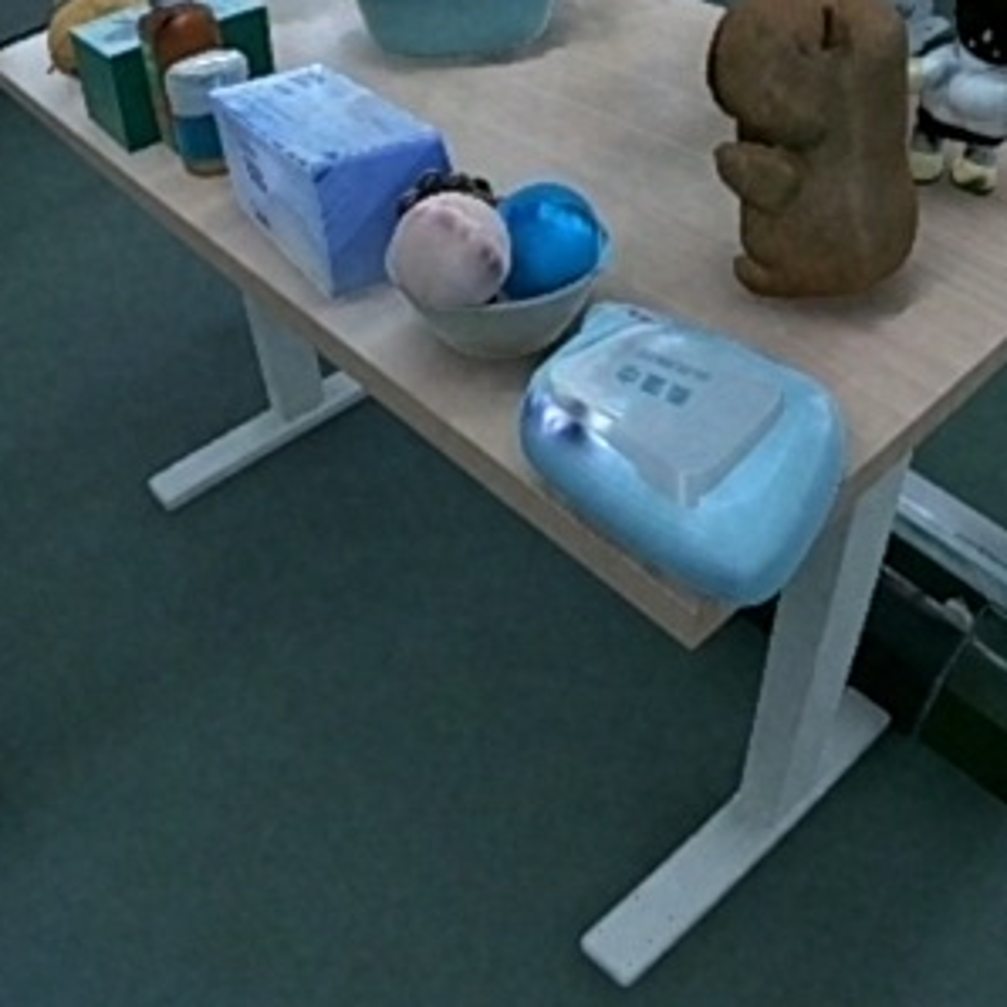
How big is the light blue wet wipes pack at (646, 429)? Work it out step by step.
True size ≈ 14.8 cm
Endpoints: (534, 373), (823, 518)
Apparent size = √((823 − 534)² + (518 − 373)²) = 323 px
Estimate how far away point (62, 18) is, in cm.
80.0
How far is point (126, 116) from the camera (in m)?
0.711
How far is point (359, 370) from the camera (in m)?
0.544
